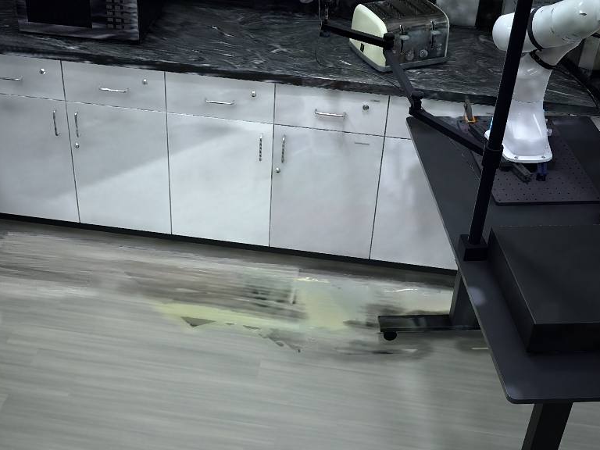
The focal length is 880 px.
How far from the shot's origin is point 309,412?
9.706 feet

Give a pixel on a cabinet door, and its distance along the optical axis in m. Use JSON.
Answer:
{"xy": [342, 182], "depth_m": 3.289}

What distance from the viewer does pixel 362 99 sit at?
3079 millimetres

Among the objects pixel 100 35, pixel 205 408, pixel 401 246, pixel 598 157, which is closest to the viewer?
pixel 598 157

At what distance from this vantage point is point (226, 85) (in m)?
3.12

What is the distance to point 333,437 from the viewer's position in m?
2.88

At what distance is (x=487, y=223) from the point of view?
236.7 cm

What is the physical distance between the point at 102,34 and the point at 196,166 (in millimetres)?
588

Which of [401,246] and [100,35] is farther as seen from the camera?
[401,246]

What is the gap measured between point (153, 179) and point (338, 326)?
90.6 cm

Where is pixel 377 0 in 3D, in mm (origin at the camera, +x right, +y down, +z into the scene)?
(304, -879, 3471)

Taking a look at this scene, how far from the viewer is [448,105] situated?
3047mm

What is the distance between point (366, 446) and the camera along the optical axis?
285.4cm

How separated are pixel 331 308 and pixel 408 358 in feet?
1.22

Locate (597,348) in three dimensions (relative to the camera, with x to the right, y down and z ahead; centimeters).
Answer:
(65.9, 27.3, 197.6)

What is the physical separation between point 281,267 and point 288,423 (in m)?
0.81

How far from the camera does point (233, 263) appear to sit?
3573 millimetres

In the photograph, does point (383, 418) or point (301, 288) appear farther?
point (301, 288)
